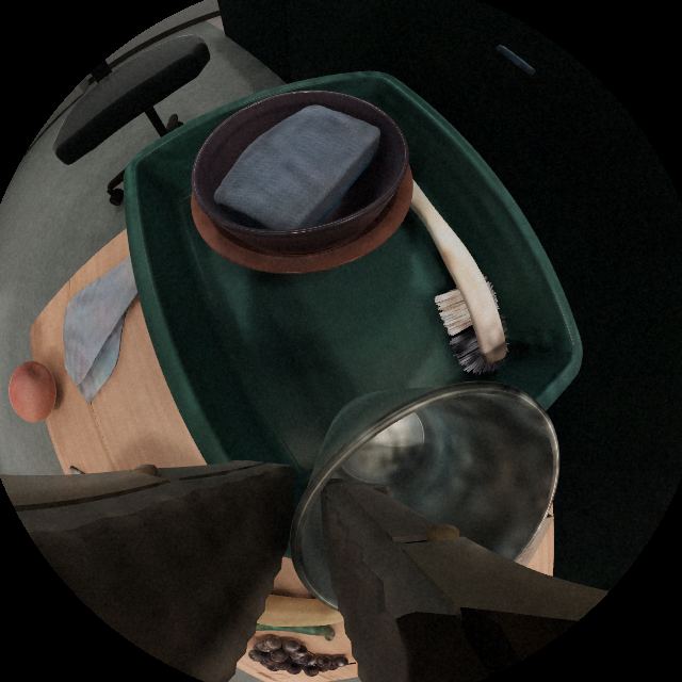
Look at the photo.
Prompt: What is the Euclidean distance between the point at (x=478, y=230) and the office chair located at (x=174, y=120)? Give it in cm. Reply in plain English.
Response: The Euclidean distance from the point at (x=478, y=230) to the office chair located at (x=174, y=120) measures 111.6 centimetres.

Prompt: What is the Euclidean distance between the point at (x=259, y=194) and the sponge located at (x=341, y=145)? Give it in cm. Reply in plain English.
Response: The Euclidean distance from the point at (x=259, y=194) to the sponge located at (x=341, y=145) measures 6.4 centimetres.

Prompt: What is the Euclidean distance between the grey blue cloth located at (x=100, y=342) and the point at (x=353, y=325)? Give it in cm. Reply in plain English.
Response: The Euclidean distance from the grey blue cloth located at (x=100, y=342) to the point at (x=353, y=325) measures 25.7 centimetres.

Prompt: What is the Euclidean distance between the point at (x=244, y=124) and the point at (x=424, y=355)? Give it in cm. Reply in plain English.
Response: The Euclidean distance from the point at (x=244, y=124) to the point at (x=424, y=355) measures 24.1 centimetres.

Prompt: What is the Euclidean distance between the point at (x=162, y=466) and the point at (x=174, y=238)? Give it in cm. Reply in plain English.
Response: The Euclidean distance from the point at (x=162, y=466) to the point at (x=174, y=238) measures 21.2 centimetres.

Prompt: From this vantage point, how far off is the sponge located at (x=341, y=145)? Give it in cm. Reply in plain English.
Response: From the look of it, the sponge located at (x=341, y=145) is 13.3 centimetres from the camera.

